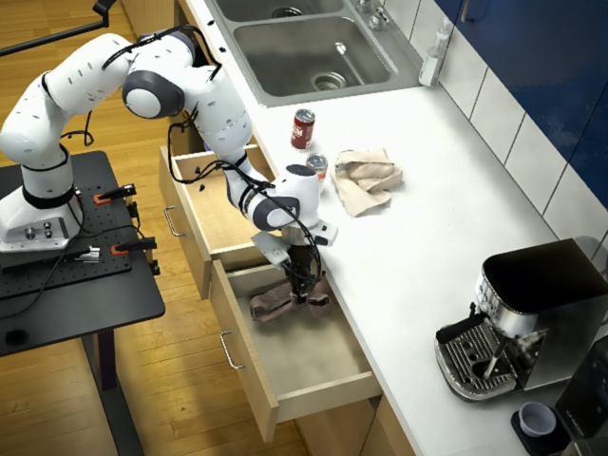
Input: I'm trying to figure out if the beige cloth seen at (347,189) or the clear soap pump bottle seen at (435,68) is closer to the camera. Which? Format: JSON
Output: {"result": "beige cloth"}
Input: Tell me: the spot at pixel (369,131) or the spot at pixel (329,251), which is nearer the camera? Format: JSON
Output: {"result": "spot at pixel (329,251)"}
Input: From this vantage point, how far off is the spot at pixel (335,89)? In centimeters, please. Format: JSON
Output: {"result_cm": 255}
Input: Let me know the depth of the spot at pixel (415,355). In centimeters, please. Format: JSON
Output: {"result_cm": 191}
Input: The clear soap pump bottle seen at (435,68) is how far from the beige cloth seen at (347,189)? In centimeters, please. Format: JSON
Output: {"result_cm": 58}
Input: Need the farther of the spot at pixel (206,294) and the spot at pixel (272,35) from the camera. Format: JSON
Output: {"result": "spot at pixel (272,35)"}
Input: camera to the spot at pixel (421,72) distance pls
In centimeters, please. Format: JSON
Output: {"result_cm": 259}
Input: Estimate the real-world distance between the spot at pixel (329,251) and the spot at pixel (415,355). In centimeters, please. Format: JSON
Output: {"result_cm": 35}
